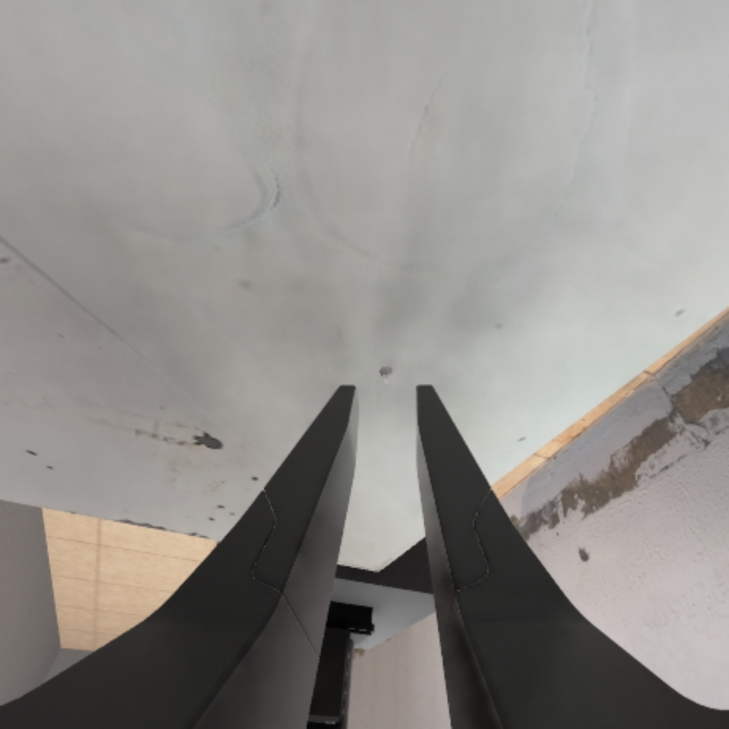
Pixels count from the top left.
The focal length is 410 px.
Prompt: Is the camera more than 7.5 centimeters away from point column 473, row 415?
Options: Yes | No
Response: Yes

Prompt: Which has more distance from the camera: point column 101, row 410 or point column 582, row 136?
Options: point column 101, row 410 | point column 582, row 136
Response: point column 101, row 410

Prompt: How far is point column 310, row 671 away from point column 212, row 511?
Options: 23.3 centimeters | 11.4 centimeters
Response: 11.4 centimeters

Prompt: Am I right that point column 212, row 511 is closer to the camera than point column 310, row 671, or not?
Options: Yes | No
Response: No

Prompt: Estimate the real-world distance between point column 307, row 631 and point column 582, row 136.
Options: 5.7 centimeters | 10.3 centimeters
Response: 10.3 centimeters

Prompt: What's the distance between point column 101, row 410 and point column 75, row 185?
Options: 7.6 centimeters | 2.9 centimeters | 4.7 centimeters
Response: 7.6 centimeters

